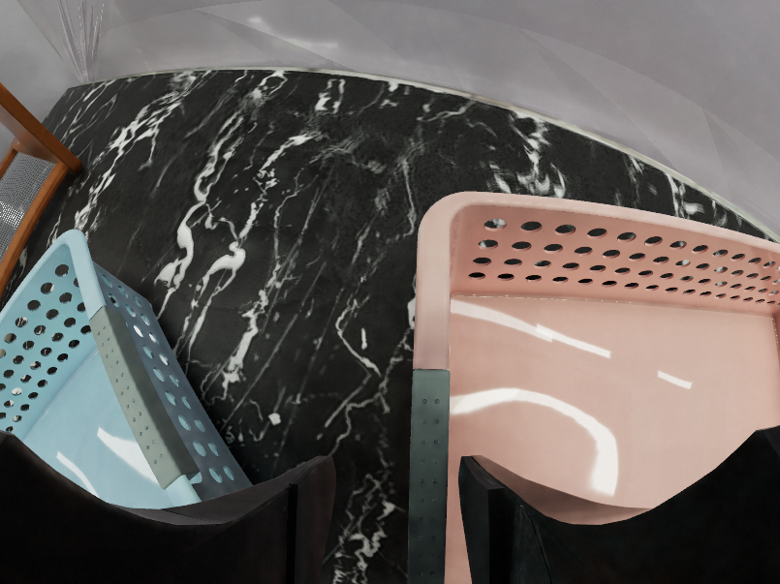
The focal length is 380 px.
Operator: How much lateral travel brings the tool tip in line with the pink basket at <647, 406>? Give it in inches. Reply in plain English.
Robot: Measured sideways from the fingers, the position of the pink basket at <647, 406> is 5.5 in right.
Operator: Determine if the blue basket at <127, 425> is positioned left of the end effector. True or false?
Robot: True.
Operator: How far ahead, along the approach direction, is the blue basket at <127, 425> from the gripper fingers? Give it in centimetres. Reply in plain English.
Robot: The gripper's remaining advance to be level with the blue basket at <127, 425> is 4.5 cm.
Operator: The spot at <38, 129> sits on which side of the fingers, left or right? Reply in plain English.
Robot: For alignment with the spot at <38, 129>, the direction of travel is left.
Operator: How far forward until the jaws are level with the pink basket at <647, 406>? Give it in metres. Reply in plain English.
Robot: Depth-wise, along the approach, the pink basket at <647, 406> lies in front of the fingers by 0.055 m.
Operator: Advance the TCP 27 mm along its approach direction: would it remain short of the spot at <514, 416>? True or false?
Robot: True.
